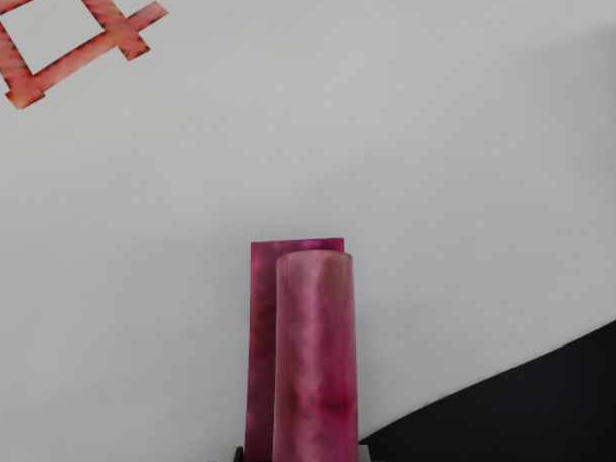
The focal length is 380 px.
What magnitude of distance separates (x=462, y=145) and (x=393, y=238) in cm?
7.2

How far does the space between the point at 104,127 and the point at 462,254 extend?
0.216 m

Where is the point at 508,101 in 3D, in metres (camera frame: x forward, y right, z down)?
(0.227, 0.121, -0.078)

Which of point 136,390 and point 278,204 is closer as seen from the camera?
point 136,390

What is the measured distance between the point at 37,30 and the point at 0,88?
4.8cm

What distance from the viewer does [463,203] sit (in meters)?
0.205

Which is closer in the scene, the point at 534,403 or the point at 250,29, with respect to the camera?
the point at 534,403

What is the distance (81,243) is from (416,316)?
177 millimetres

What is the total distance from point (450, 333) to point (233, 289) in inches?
4.29

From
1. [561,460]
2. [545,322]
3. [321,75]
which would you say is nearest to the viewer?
[561,460]

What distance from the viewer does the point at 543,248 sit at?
0.641 ft

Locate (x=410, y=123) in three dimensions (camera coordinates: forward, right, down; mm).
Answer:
(223, 61, -64)

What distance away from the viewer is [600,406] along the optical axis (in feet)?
0.549

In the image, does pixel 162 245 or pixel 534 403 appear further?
pixel 162 245

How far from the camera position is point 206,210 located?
20.7cm

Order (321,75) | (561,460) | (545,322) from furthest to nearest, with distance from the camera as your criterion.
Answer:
(321,75) → (545,322) → (561,460)

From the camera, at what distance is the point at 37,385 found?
0.178m

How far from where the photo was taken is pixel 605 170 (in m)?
0.210

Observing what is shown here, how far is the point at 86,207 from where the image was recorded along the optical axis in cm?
20.9

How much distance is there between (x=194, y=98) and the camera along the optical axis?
232 mm

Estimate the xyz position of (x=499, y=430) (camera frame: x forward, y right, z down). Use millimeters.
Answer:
(165, 85, 89)

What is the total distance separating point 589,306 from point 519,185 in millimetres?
71

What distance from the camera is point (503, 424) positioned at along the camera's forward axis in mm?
166
